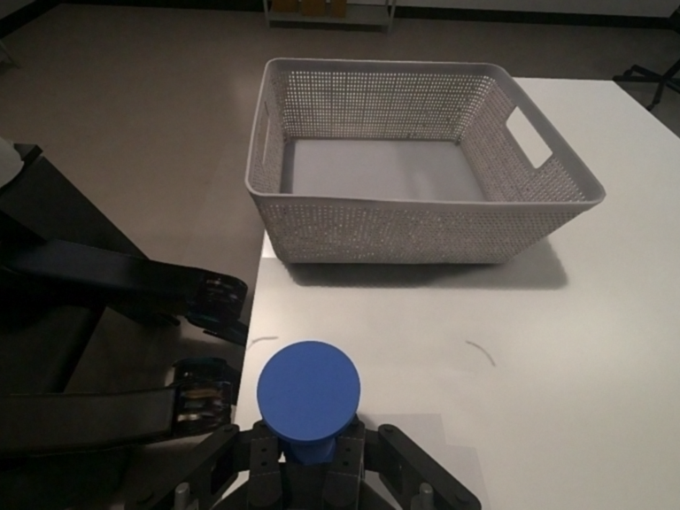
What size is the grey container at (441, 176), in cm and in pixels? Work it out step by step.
Real span ≈ 35.6 cm
Opposite edges: (247, 159), (587, 168)
Span in the image = sqrt((587 - 247)^2 + (168 - 159)^2) = 340 px
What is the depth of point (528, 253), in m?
0.359
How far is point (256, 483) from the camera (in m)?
0.097
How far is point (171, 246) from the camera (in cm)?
125.1
